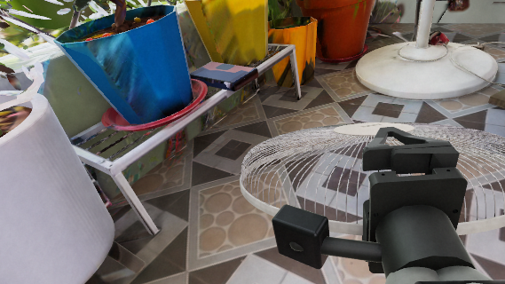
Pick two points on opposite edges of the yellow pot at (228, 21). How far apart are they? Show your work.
True span ≈ 17.3 cm
Edge pixels: (197, 31), (267, 20)
Span in the image = √((267 − 197)² + (31 − 20)²) = 71 px
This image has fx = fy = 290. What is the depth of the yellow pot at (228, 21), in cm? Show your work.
Depth = focal length × true span ÷ span in the image = 290 × 17.3 ÷ 71 = 70.7 cm
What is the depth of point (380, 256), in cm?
21.2
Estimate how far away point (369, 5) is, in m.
1.003
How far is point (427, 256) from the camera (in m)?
0.180
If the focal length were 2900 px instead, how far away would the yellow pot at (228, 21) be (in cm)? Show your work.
Depth = focal length × true span ÷ span in the image = 2900 × 17.3 ÷ 71 = 706.6 cm
